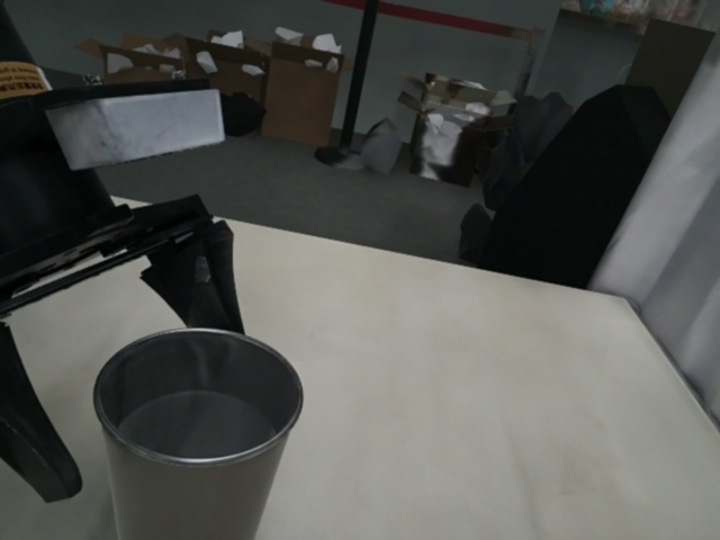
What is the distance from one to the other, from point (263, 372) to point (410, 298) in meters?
0.340

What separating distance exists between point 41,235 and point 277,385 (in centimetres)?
12.4

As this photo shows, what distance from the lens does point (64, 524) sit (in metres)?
0.324

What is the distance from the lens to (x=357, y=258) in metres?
0.679

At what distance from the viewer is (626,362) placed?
59.5cm

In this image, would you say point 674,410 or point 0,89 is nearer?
point 0,89

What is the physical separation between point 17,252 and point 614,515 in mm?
398

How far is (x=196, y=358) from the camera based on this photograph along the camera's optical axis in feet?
0.985

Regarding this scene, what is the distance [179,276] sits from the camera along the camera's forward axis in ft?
1.019

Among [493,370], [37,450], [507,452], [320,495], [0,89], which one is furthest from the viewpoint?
[493,370]

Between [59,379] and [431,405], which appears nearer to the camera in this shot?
[59,379]

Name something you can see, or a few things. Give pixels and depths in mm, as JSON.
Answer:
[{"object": "metal cup", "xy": [171, 422], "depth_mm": 286}]

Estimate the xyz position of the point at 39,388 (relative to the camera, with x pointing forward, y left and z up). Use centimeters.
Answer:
(40.8, 21.9, -8.1)

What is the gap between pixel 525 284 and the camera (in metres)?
0.708

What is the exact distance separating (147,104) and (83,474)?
24.4cm

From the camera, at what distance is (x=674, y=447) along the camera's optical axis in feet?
1.615

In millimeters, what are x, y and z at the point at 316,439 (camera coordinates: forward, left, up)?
(419, 30, -119)

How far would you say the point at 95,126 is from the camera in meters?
0.200
